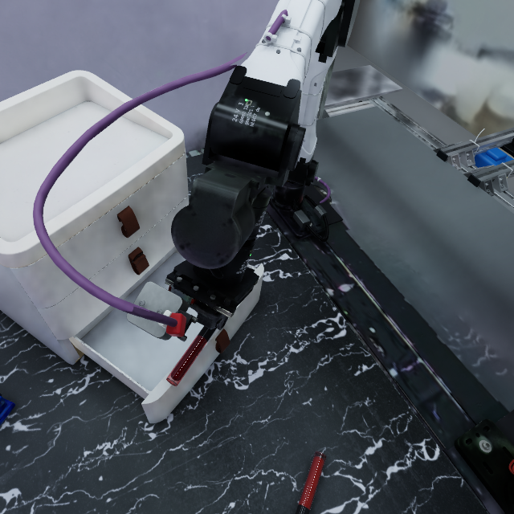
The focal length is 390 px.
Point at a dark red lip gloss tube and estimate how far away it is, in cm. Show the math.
Pixel: (181, 371)
Edge pixels: (170, 383), (203, 337)
Span in the image = √((203 − 170)² + (383 − 337)²) = 57 px
Real span ≈ 6.7 cm
Distance from the camera = focal length × real span / span in the image = 390 × 6.7 / 57 = 45.8 cm
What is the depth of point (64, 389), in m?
0.545
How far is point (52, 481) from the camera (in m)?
0.474
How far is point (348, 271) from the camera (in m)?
0.727
